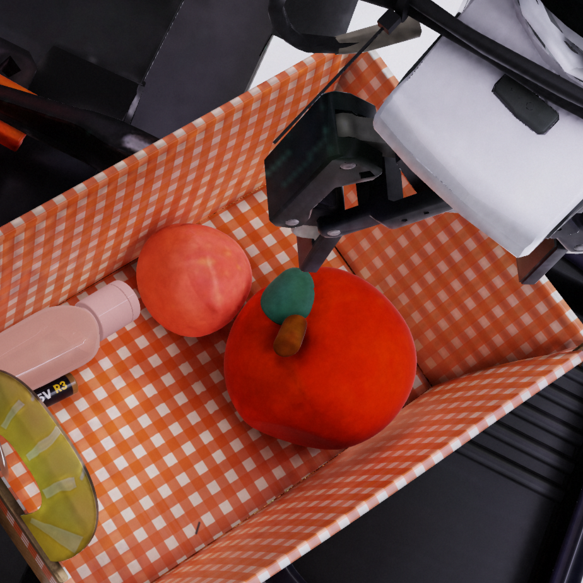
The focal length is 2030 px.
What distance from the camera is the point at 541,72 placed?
0.594m

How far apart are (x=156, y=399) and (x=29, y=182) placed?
0.122 meters

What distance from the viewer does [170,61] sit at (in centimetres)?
194.7

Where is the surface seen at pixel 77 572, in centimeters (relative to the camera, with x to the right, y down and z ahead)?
(-9.2, 12.1, 88.0)

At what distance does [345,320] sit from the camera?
0.883 m

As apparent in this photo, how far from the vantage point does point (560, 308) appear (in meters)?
0.909

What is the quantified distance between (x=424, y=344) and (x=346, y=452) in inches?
2.63

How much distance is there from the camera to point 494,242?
0.917 m

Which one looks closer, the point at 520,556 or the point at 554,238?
the point at 554,238

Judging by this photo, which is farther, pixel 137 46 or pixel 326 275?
pixel 137 46

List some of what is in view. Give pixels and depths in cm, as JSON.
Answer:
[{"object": "pinkish red toy fruit", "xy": [209, 271], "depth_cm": 89.9}, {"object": "large red plush apple", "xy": [334, 330], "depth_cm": 88.1}]

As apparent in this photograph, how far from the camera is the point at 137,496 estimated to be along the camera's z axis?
90.4 cm

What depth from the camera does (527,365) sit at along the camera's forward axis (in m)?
0.915

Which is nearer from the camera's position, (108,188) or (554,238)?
(554,238)

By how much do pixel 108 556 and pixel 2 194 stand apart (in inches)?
7.11

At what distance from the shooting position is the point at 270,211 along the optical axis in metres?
0.736

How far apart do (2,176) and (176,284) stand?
4.42 inches

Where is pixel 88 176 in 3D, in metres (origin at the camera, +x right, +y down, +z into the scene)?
(-0.097, -0.054, 0.966)
